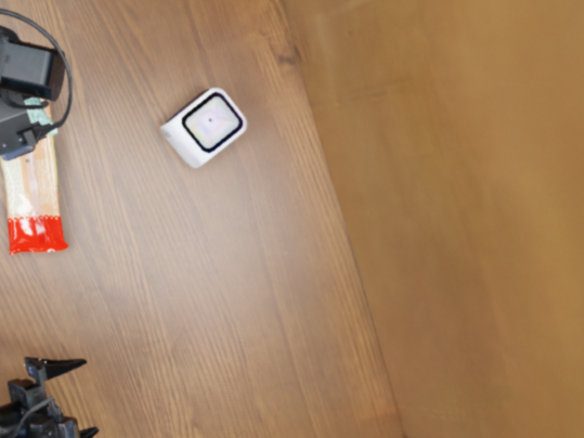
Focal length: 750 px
Question: Which one is closer up, the surface at (513, 237) or the surface at (316, 247)?
Answer: The surface at (513, 237)

Question: What distance is the rounded white box at pixel (198, 134) from the camera at? Roughly is fine.
Answer: 1.2 m

Question: How much distance separates the camera from the surface at (264, 243)? Roughly is fine.
Answer: 1.3 m

Question: Guess how far the surface at (77, 53) is from the lens. Roughly is fine.
Answer: 1.2 m

Question: What is the direct line distance between the surface at (264, 243) and the surface at (316, 247)? Roughly is fine.
Answer: 0.1 m

Question: Please report the distance between the lens and the surface at (121, 204). Roughly is fine.
Answer: 1.2 m

